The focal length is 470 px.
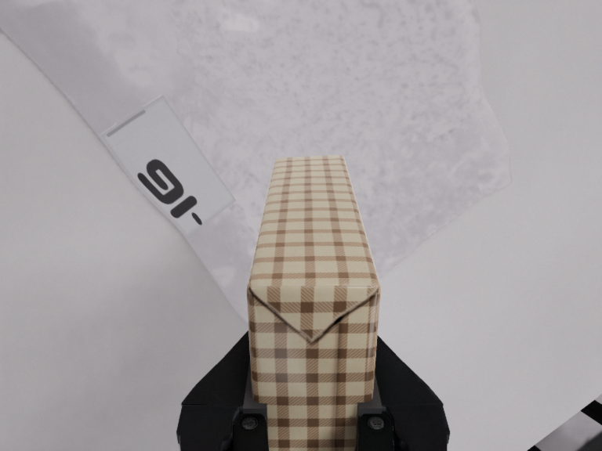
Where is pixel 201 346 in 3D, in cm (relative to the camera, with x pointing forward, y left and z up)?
(28.1, 6.0, -7.3)

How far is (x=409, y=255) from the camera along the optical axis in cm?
33.1

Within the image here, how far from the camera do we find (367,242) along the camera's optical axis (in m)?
0.125

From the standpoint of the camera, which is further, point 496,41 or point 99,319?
point 496,41

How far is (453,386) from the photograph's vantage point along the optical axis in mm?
390

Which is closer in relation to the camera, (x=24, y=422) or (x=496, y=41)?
(x=24, y=422)

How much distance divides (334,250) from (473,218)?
25.8 cm

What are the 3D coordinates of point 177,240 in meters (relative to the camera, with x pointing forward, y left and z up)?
(0.257, 0.068, -0.008)

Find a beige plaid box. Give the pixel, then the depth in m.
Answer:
(328,362), 0.114 m

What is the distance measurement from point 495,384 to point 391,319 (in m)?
0.148

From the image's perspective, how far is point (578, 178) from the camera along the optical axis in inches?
15.14

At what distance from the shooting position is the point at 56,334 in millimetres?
244

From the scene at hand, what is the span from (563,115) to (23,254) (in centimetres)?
37.4

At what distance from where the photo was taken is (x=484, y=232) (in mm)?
355

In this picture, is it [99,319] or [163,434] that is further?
[163,434]

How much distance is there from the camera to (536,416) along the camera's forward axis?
455 millimetres

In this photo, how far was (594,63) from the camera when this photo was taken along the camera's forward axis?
0.356 m

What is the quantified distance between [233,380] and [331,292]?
4.3 centimetres
